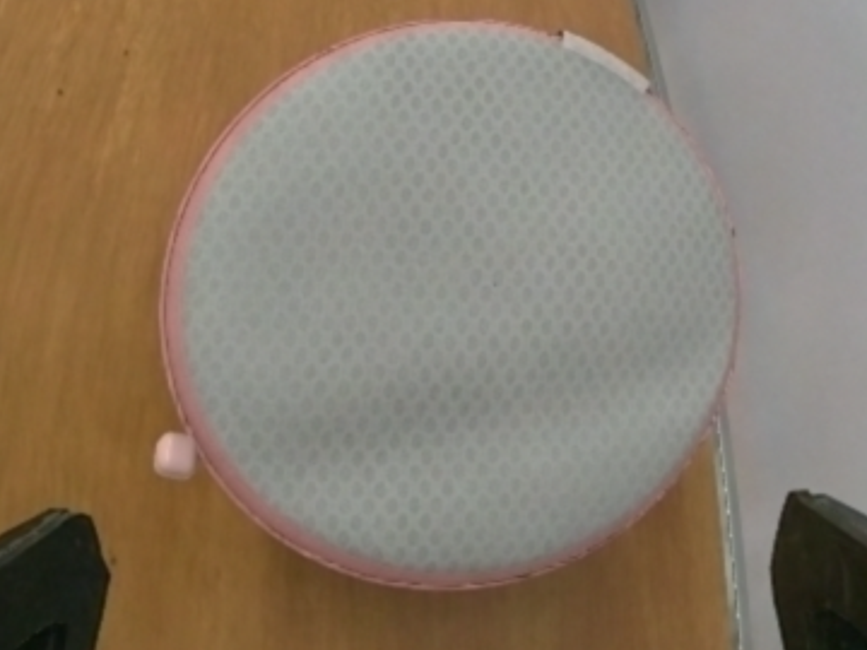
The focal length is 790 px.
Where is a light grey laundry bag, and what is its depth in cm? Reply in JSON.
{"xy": [410, 383], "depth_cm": 18.9}
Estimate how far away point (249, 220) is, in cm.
17.9
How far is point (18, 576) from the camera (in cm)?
7.6
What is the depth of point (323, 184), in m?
0.183
